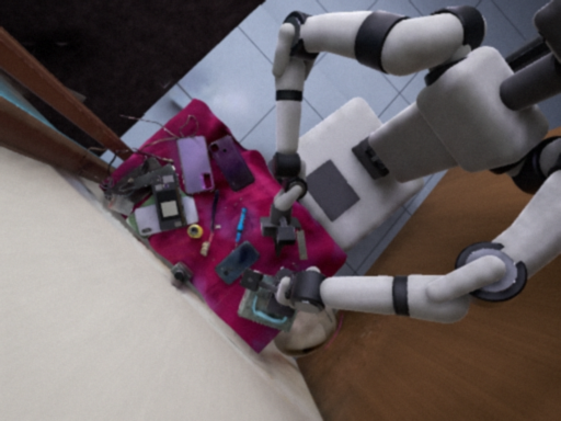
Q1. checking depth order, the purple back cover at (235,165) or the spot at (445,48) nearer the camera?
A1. spot at (445,48)

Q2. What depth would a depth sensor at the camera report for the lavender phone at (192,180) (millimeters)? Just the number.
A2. 923

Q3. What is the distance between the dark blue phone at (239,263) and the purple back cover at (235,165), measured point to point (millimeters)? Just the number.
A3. 284

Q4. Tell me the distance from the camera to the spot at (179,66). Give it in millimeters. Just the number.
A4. 1449

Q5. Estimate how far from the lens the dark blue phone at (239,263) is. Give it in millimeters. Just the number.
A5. 927

